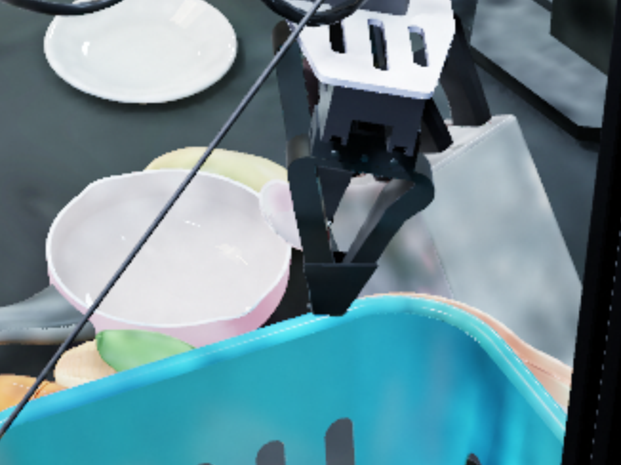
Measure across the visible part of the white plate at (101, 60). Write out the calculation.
Actual size ≈ 9.9 cm
Edge pixels: (43, 44), (236, 44)
Apparent size = 236 − 43 = 193 px
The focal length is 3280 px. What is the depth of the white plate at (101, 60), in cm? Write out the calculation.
Depth = focal length × actual size / apparent size = 3280 × 9.9 / 193 = 168.2 cm
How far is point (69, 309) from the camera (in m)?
1.496
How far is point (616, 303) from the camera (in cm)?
98.6
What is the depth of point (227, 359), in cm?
131.8
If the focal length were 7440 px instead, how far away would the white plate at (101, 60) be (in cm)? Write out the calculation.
Depth = focal length × actual size / apparent size = 7440 × 9.9 / 193 = 381.6 cm
